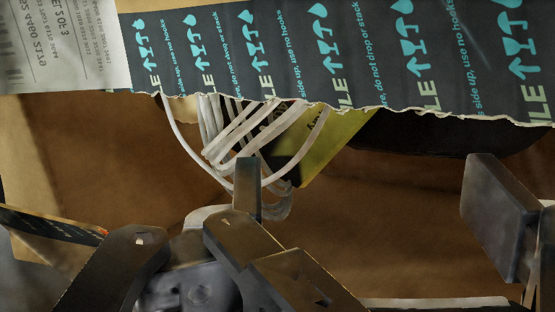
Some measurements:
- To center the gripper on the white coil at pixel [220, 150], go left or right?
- Left.
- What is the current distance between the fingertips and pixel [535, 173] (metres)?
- Approx. 0.257 m.
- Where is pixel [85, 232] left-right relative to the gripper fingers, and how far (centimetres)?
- Left by 11.7 cm.
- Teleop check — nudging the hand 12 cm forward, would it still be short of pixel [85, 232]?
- No.
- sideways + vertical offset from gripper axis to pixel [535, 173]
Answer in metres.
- Right by 0.159 m, then down by 0.086 m.
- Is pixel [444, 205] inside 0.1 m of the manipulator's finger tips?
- No.
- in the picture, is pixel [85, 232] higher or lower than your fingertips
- Lower.
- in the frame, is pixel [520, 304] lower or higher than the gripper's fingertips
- Lower.
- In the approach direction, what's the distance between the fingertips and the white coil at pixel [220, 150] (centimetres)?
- Approx. 12.1 cm.
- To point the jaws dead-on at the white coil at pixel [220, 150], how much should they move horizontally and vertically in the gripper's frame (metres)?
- Left by 0.053 m, then down by 0.040 m.
